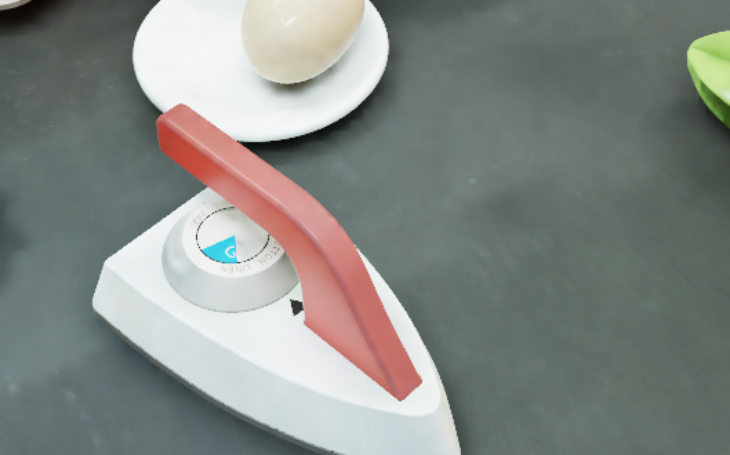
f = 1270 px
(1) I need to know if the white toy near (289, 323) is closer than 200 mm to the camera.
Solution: no
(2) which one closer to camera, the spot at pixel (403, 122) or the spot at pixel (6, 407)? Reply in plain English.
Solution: The spot at pixel (6, 407).
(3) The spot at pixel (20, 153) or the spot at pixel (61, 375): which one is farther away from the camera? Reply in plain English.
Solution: The spot at pixel (20, 153).
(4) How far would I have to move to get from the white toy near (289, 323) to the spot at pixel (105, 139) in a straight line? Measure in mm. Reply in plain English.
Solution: Just about 131 mm.
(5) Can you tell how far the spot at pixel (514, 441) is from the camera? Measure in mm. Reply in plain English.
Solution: Close to 394 mm.
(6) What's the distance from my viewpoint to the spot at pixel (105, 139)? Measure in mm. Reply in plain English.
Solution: Approximately 478 mm.
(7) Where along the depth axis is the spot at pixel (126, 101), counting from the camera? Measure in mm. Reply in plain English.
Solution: Around 491 mm.
